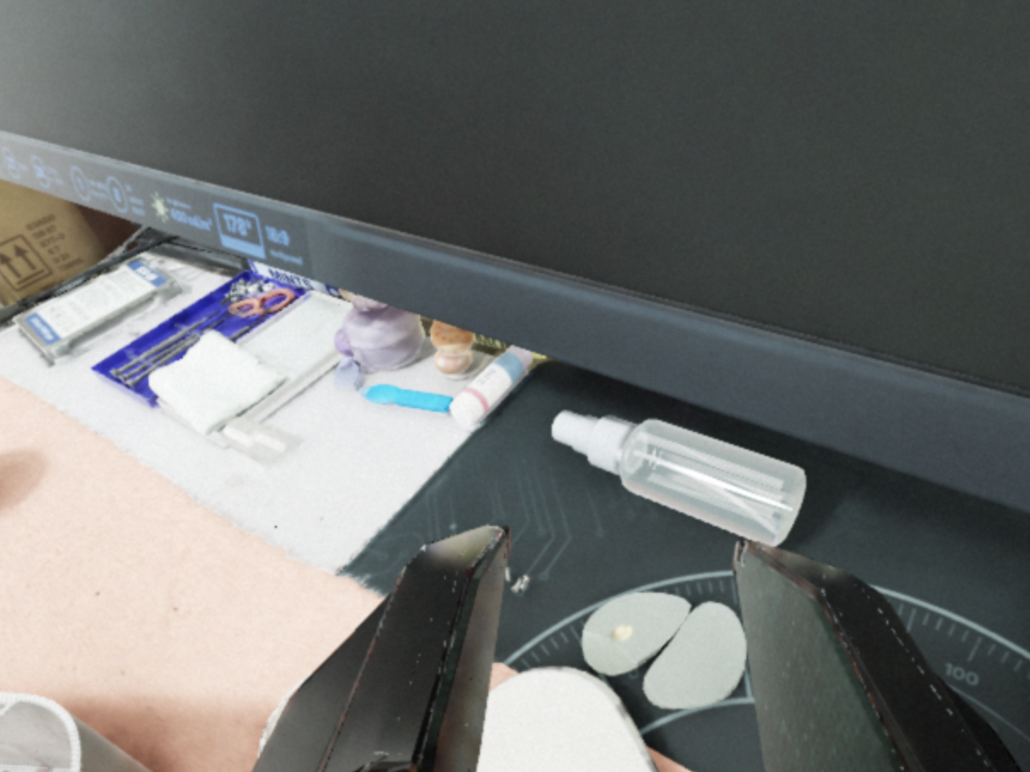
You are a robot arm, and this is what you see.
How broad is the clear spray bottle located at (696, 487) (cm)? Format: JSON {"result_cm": 3.2}
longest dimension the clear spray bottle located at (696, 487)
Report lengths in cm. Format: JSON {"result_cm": 7.3}
